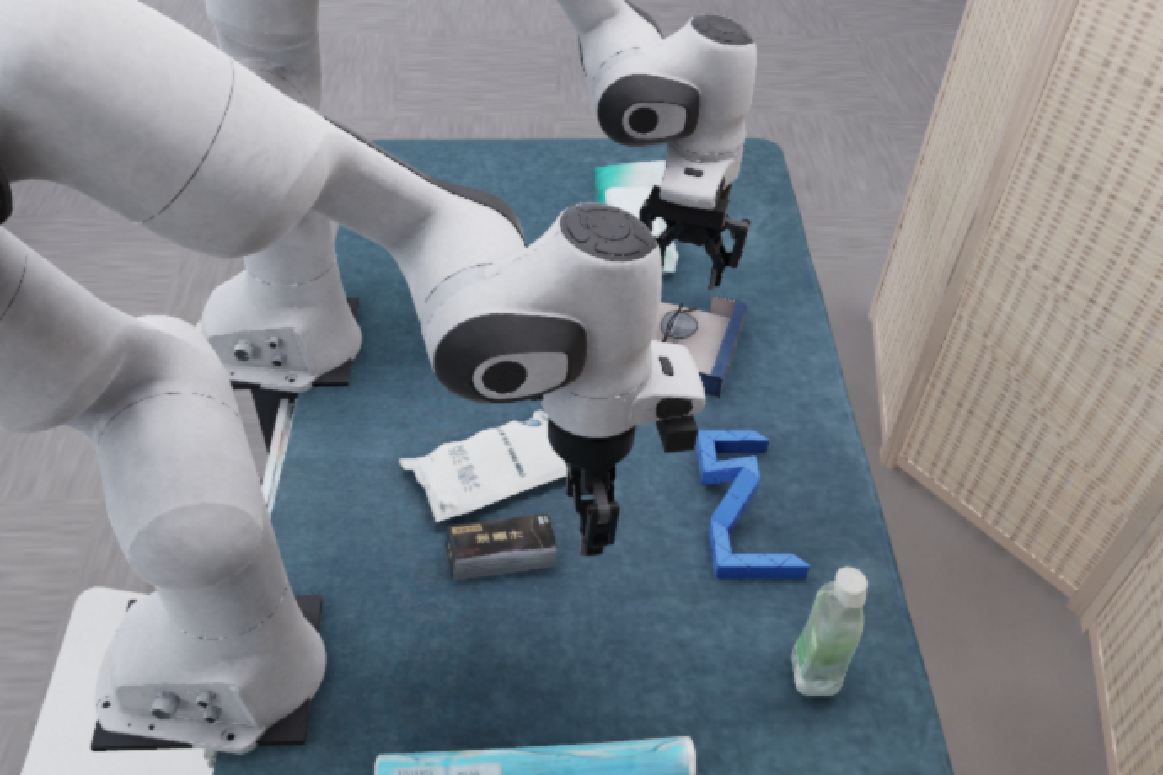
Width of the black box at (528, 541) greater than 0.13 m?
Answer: no
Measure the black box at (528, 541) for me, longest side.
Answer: 0.119 m
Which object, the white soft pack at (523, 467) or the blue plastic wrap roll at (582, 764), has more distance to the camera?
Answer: the white soft pack
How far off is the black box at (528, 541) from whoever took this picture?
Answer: 1.153 m
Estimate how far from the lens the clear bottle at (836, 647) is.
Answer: 1.006 m
